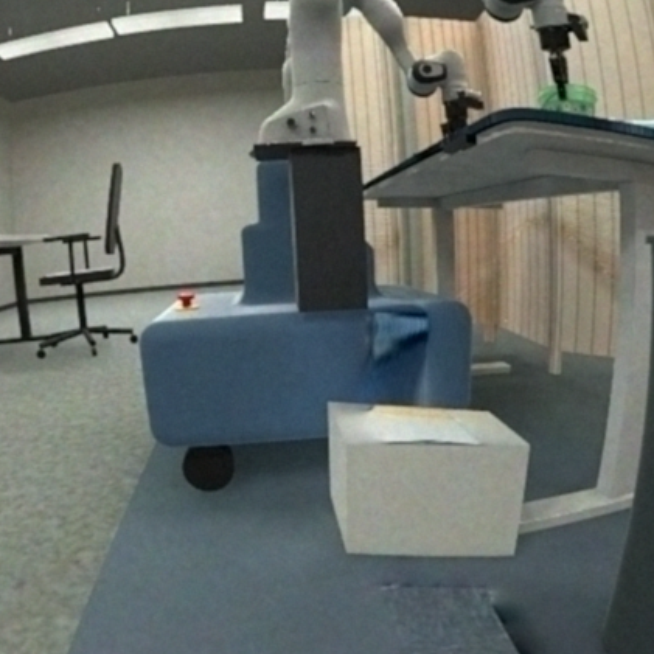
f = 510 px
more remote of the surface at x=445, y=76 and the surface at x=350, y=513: surface at x=445, y=76
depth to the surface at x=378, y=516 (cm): 84.5
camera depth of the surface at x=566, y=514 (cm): 89.3
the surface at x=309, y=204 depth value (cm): 98.8
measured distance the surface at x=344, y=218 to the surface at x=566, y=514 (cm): 73.9
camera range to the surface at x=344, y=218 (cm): 100.0
